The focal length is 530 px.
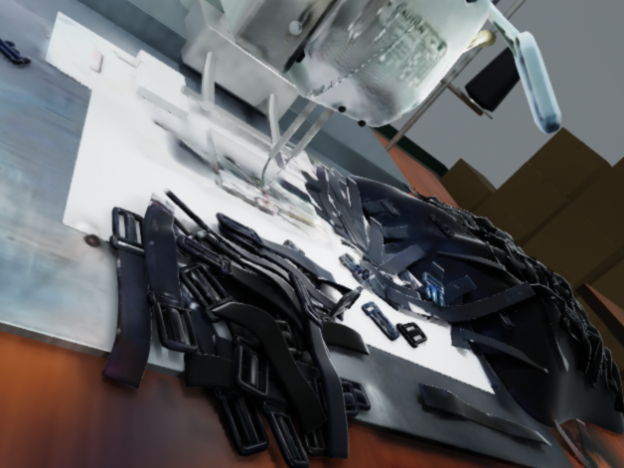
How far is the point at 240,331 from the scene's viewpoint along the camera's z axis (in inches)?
13.70

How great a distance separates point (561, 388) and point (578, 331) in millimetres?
86

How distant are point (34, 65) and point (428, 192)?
2.996 ft

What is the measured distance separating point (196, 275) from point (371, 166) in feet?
1.802

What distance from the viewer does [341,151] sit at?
2.687ft

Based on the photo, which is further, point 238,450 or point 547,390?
point 547,390

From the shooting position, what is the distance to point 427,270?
0.672 meters

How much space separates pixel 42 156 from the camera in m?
0.351

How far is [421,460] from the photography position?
0.396 m

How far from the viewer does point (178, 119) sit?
1.780 feet

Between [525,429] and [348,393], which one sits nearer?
[348,393]

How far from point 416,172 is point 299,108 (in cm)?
57.7

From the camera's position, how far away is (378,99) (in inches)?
17.96

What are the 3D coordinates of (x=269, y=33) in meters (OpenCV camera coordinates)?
(-0.032, -0.153, 0.406)

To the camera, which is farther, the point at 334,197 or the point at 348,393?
the point at 334,197

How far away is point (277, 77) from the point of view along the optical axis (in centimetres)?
68.2

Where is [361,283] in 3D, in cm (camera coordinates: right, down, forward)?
(5.0, 5.0, 53.8)
